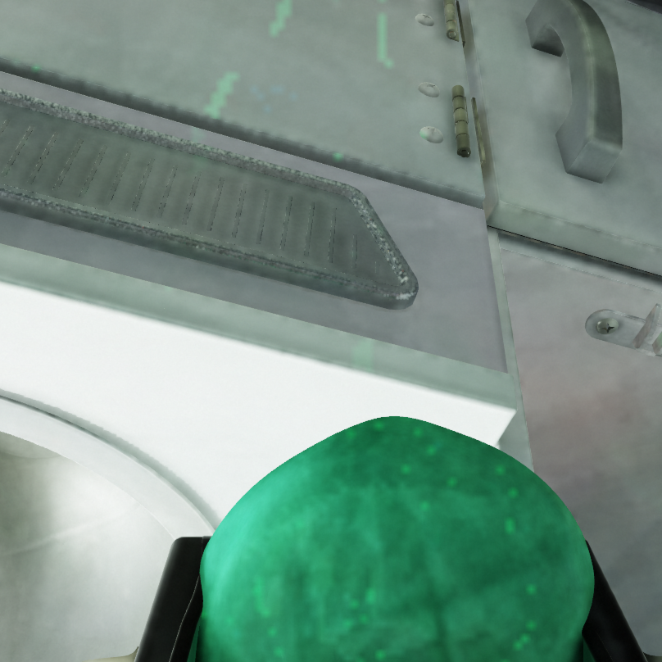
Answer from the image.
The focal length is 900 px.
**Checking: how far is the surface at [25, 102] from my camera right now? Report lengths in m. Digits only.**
0.237

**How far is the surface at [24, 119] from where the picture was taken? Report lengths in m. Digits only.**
0.233

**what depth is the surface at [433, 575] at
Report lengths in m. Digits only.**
0.113

